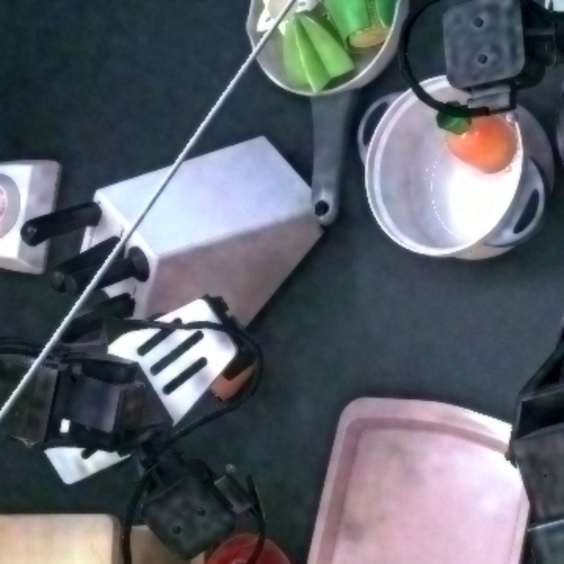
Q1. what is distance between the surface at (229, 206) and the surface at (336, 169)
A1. roughly 0.07 m

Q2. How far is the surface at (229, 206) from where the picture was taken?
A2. roughly 1.94 m

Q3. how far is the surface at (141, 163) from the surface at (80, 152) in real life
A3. roughly 0.06 m

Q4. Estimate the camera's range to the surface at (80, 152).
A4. roughly 2.11 m

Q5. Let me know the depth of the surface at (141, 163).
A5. roughly 2.08 m

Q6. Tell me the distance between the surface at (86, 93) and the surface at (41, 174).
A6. roughly 0.07 m

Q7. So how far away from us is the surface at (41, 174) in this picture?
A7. roughly 2.11 m

